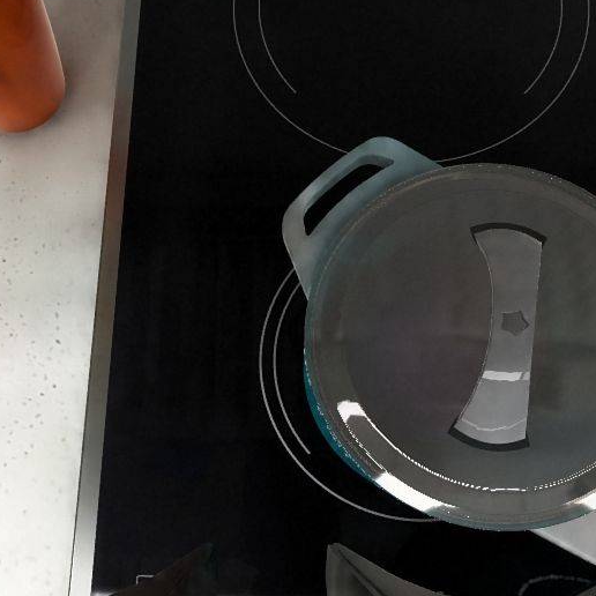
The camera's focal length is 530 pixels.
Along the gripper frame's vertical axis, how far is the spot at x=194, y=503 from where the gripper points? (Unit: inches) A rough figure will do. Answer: down 3 inches
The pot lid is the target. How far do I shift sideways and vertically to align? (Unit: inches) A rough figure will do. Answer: right 2 inches, up 2 inches
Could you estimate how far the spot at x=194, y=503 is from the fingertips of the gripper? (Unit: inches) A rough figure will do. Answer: 5 inches
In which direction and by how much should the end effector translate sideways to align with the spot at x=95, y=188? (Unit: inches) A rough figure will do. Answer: left 3 inches
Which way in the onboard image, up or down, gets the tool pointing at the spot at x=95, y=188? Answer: up
